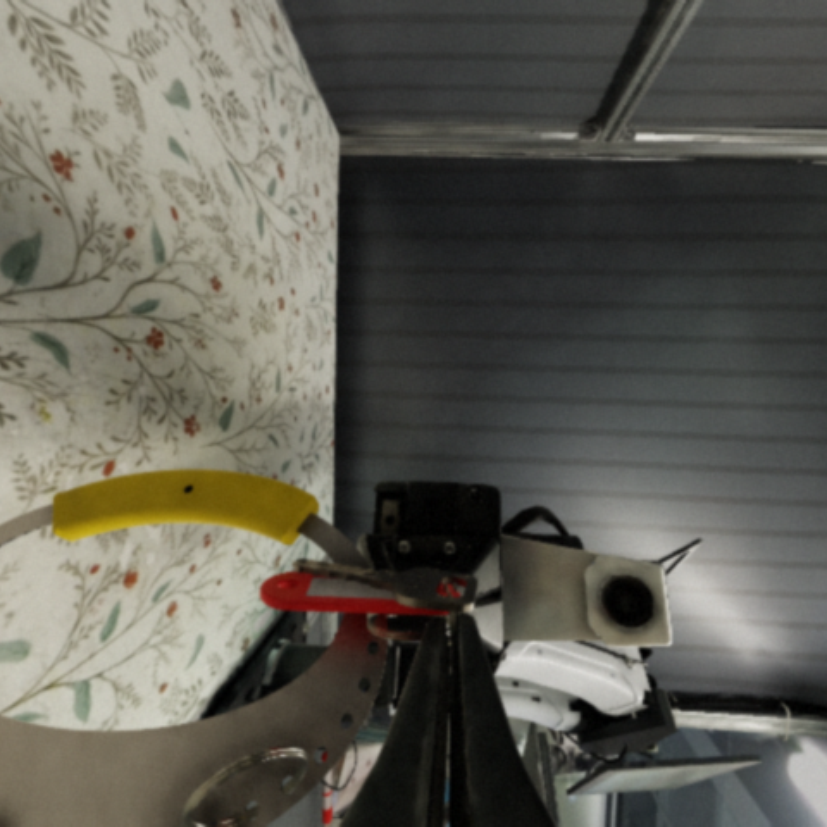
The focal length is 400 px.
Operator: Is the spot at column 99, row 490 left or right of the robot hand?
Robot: left
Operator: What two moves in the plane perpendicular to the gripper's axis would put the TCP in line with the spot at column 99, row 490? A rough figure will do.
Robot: 11cm to the left / 1cm up
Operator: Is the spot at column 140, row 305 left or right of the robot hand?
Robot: left
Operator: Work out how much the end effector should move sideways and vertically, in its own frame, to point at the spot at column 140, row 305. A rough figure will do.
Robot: 21cm to the left / 3cm up
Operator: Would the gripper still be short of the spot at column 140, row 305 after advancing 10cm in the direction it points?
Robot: yes
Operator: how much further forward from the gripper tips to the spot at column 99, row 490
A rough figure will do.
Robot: 4cm
